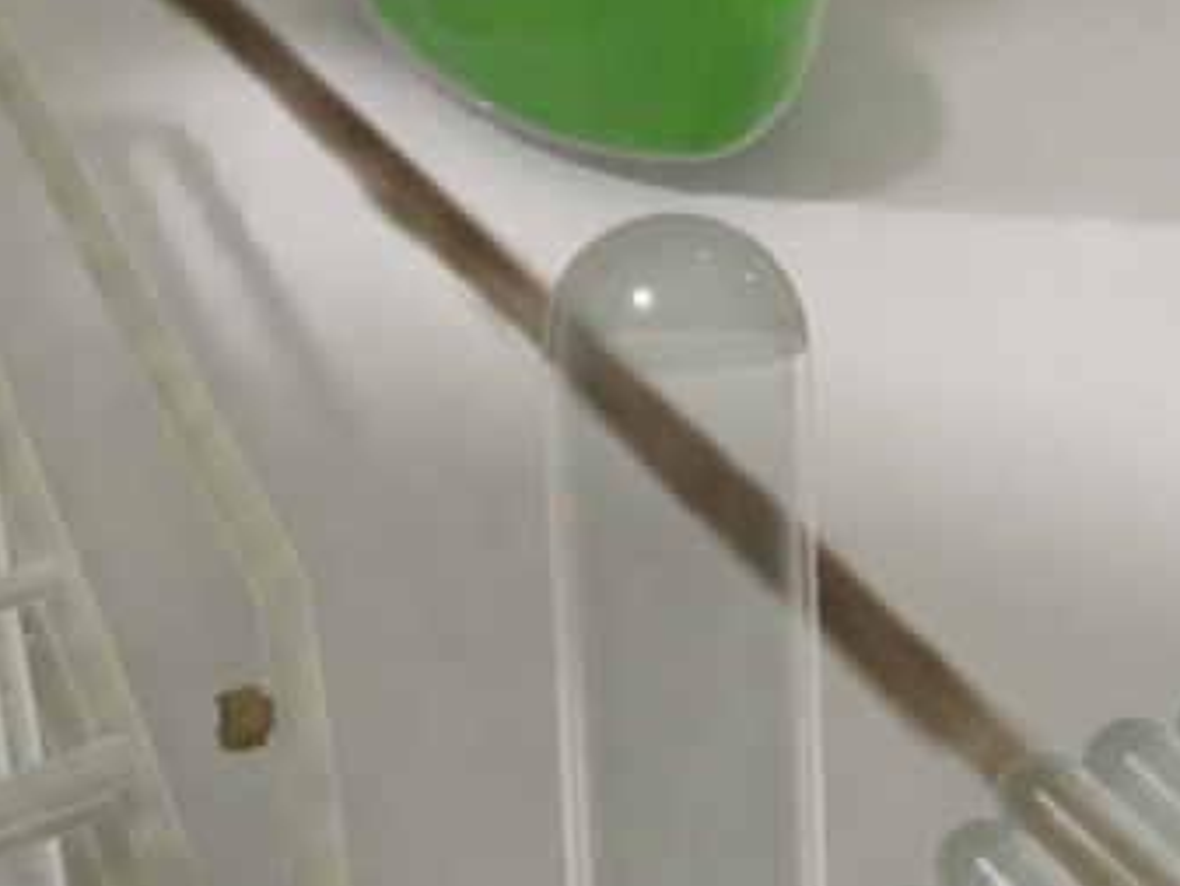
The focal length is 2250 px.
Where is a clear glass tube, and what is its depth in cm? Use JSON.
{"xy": [716, 674], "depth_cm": 9.2}
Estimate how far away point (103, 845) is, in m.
0.187
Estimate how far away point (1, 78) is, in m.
0.194
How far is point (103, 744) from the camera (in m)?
0.154
